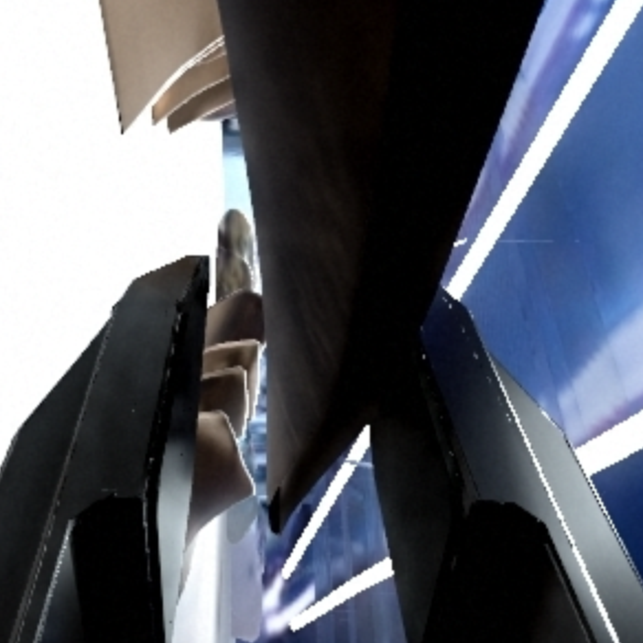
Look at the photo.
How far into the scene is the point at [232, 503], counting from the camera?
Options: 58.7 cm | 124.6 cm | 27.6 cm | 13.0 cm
124.6 cm
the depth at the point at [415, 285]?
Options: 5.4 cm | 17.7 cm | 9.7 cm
5.4 cm
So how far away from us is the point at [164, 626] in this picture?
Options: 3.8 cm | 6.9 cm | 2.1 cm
6.9 cm
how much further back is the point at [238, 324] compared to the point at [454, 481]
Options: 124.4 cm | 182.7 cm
124.4 cm
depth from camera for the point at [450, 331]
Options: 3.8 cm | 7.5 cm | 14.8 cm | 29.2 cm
7.5 cm
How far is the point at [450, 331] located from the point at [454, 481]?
1.9 cm.
